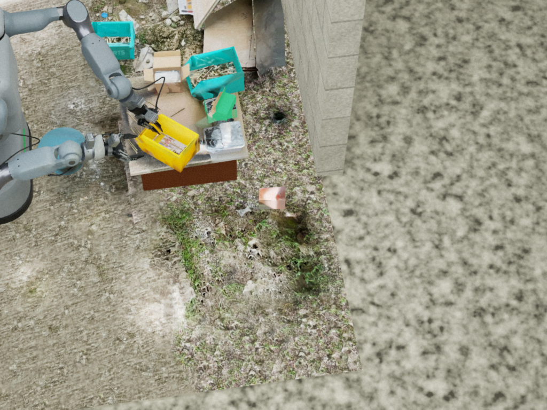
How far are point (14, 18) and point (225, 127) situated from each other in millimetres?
977

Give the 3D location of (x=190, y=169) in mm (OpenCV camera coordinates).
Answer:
(-363, -155, 4538)

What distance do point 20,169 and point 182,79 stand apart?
863 millimetres

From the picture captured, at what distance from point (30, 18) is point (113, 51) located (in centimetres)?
82.8

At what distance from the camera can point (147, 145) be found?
14.447 ft

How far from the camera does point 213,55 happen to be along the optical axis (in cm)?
461.6

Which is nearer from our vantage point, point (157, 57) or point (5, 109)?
point (5, 109)

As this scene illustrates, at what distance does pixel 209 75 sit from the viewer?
15.213ft

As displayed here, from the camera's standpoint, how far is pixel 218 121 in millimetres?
4526

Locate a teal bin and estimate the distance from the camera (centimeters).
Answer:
[227,53], 463.2 centimeters

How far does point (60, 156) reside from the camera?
412.4 cm

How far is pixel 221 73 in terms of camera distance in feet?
15.209

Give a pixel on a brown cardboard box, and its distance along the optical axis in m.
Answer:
[159, 64], 4.625 m

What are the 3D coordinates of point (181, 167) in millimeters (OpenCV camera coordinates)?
(-391, -157, 4396)

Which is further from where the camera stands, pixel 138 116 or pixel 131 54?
pixel 131 54

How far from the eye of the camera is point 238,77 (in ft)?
14.961

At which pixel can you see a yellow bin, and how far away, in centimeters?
(178, 133), 445.2 centimeters

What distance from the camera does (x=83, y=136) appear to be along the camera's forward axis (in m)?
4.643

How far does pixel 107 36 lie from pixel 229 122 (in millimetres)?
973
